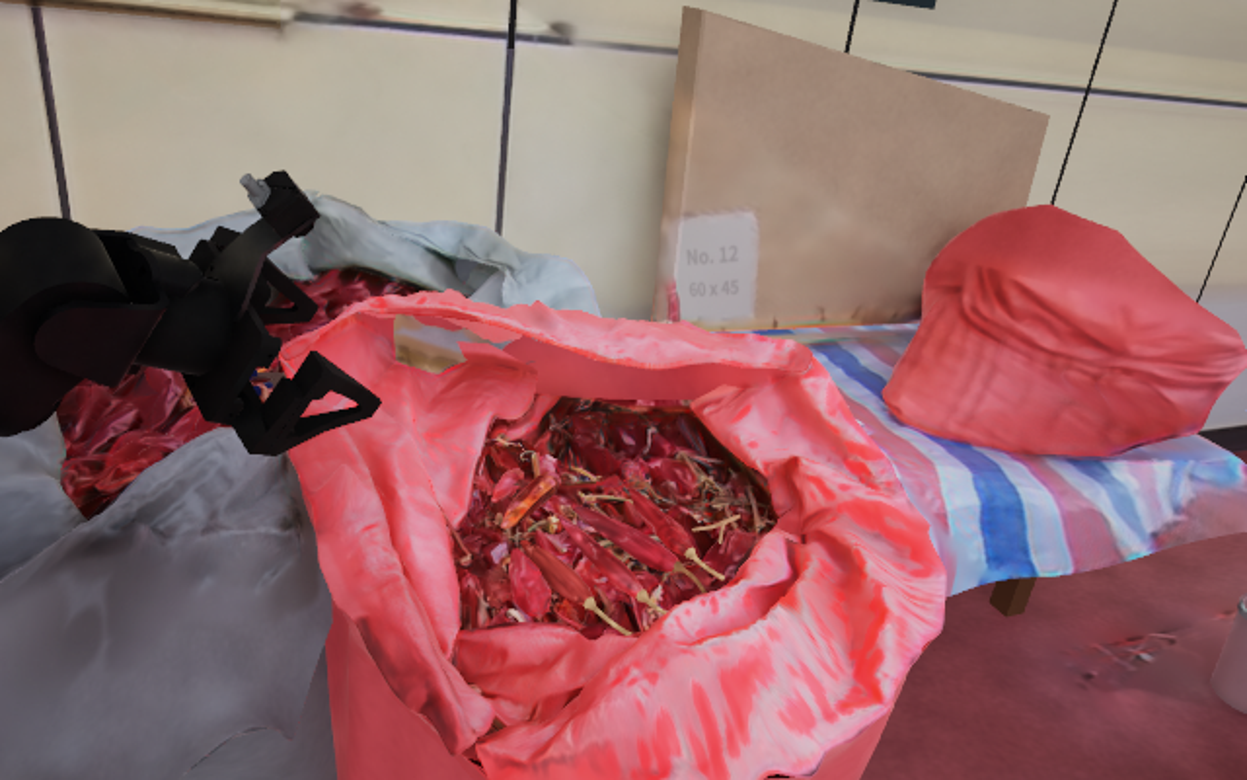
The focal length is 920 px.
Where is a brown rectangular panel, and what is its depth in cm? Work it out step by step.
Location: (768, 129)
Edge pixels: (823, 327), (866, 58)
Span in pixels = √((866 - 823)² + (327 - 58)²) = 272 px
True span ≈ 42.0 cm
Distance from the camera = focal length × true span / span in pixels = 920 × 42.0 / 272 = 142.1 cm
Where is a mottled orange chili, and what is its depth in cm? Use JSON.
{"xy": [527, 502], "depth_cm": 77.1}
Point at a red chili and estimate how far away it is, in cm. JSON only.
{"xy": [606, 564], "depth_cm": 74.1}
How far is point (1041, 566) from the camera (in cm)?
124.3
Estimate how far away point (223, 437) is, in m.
0.68
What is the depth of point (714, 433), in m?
0.87
